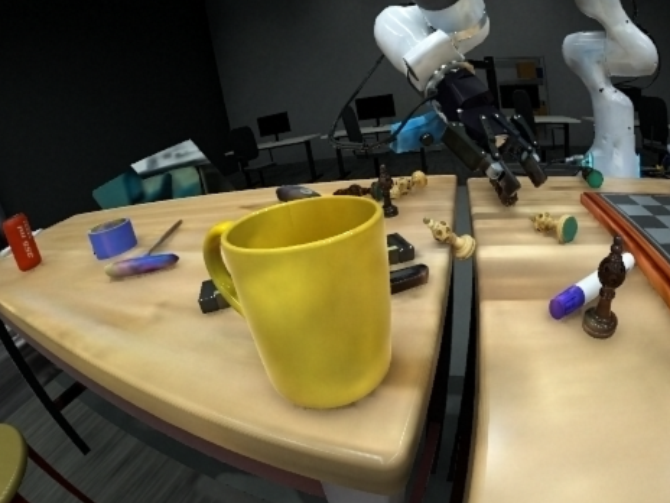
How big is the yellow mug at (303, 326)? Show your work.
Physical size ≈ 12.5 cm
Opposite edges: (289, 201), (312, 407)
Size in pixels = sqrt((312 - 289)^2 + (407 - 201)^2) = 207 px
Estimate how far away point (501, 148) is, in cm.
37.4
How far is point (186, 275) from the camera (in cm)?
40.1
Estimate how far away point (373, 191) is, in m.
0.521
